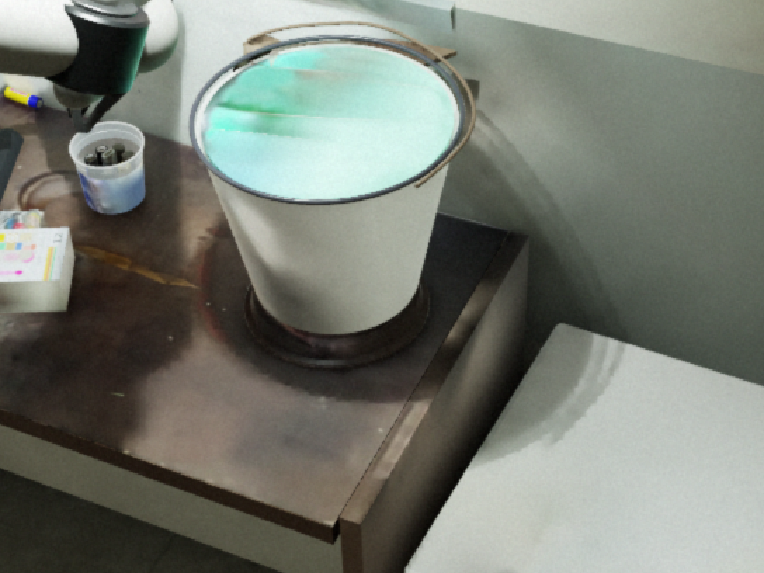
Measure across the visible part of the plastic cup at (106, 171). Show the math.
True size ≈ 10.2 cm
Opposite edges: (106, 120), (106, 213)
Apparent size = 213 - 120 = 93 px
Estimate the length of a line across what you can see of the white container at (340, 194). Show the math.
True size ≈ 22.5 cm
Opposite edges: (200, 160), (435, 218)
Apparent size = √((435 - 200)² + (218 - 160)²) = 242 px
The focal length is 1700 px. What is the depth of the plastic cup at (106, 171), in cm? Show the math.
Distance = focal length · true size / apparent size = 1700 · 10.2 / 93 = 186.5 cm
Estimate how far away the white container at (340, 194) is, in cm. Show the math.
Distance = focal length · true size / apparent size = 1700 · 22.5 / 242 = 158.1 cm
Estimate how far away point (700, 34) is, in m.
1.537
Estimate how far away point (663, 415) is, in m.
1.731
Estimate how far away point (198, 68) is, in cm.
185.6
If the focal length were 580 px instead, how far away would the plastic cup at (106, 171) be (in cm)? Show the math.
Distance = focal length · true size / apparent size = 580 · 10.2 / 93 = 63.6 cm
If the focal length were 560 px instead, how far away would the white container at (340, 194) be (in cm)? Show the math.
Distance = focal length · true size / apparent size = 560 · 22.5 / 242 = 52.1 cm
